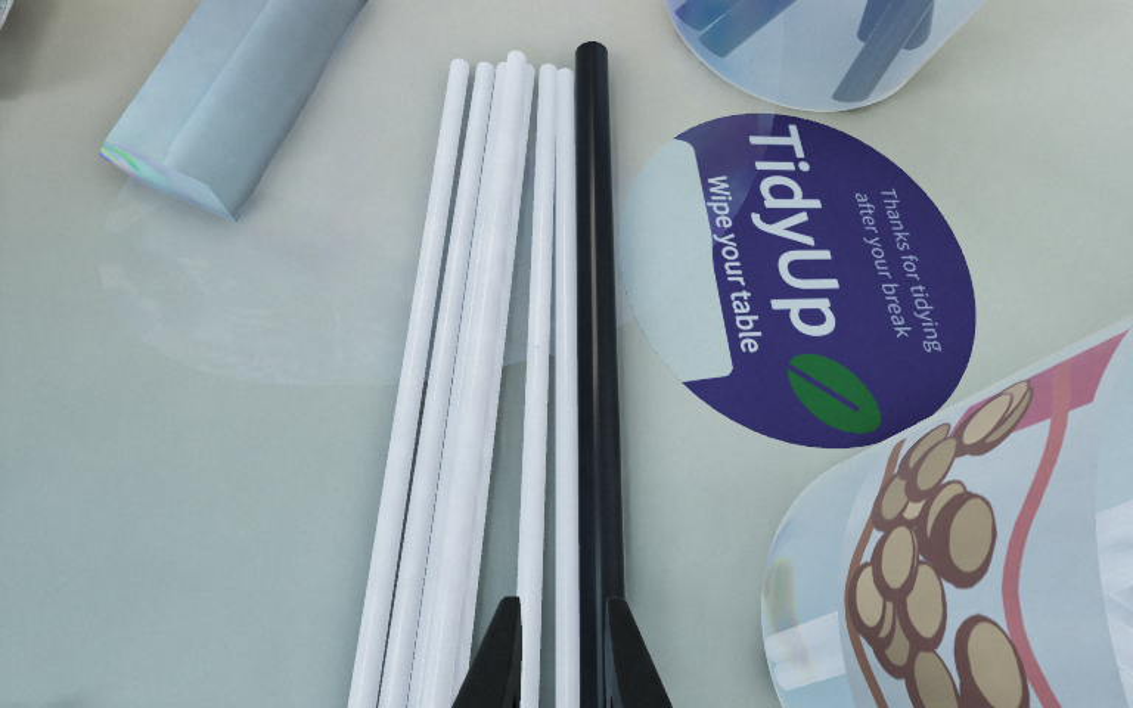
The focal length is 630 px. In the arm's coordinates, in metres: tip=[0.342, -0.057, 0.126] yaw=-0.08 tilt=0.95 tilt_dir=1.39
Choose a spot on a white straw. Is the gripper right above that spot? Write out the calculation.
White straw: pixel (471, 441)
Going straight down, the gripper lands at: (541, 611)
Gap right in the image: about -0.019 m
Gap up in the image: about 0.039 m
Image right, in the arm's axes = (cos(yaw), sin(yaw)) = (cos(-0.08), sin(-0.08)) = (0.997, -0.080)
Image up, in the arm's axes = (-sin(yaw), cos(yaw)) = (0.080, 0.997)
Move = gap right * image right + gap up * image up = -0.019 * (0.997, -0.080) + 0.039 * (0.080, 0.997) = (-0.016, 0.040) m
Goal = tip + move = (0.342, -0.057) + (-0.016, 0.040) = (0.326, -0.017) m
Length of the move = sqrt((-0.016)^2 + 0.040^2) = 0.043 m
Lined up (within 0.02 m)? 0.043 >= 0.02, so no
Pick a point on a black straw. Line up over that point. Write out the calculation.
Black straw: pixel (590, 227)
Going straight down, the gripper lands at: (541, 611)
Gap right in the image: about 0.011 m
Gap up in the image: about 0.102 m
Image right, in the arm's axes = (cos(yaw), sin(yaw)) = (cos(-0.08), sin(-0.08)) = (0.997, -0.080)
Image up, in the arm's axes = (-sin(yaw), cos(yaw)) = (0.080, 0.997)
Move = gap right * image right + gap up * image up = 0.011 * (0.997, -0.080) + 0.102 * (0.080, 0.997) = (0.019, 0.101) m
Goal = tip + move = (0.342, -0.057) + (0.019, 0.101) = (0.361, 0.044) m
Length of the move = sqrt(0.019^2 + 0.101^2) = 0.103 m
Lined up already (within 0.02 m)? 0.103 >= 0.02, so no
